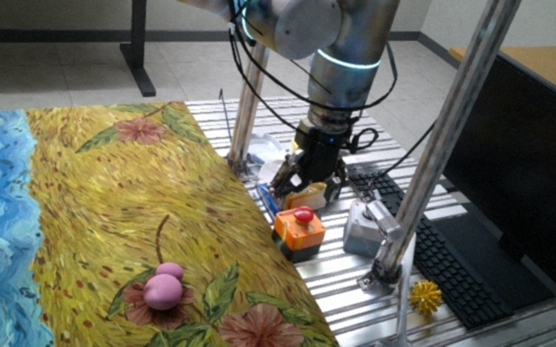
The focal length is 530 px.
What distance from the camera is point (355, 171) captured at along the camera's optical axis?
1326 mm

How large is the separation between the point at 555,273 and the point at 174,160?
830 mm

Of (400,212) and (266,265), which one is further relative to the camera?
(266,265)

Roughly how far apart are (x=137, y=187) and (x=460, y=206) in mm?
755

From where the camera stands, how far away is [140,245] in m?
0.990

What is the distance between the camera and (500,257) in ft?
3.769

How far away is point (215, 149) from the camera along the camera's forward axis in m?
1.286

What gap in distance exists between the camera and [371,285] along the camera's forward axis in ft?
3.289

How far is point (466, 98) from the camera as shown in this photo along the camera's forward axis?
0.776m

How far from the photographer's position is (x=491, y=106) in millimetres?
1133

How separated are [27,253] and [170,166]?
14.55 inches

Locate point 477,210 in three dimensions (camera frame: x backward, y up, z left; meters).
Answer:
(-1.765, -0.122, -0.660)

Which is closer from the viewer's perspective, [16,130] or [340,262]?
[340,262]

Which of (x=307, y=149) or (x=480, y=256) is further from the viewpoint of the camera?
(x=480, y=256)

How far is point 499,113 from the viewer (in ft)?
3.659

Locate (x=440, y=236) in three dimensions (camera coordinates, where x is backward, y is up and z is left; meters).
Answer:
(-1.146, -0.135, -0.348)

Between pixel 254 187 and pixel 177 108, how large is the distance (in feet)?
1.150
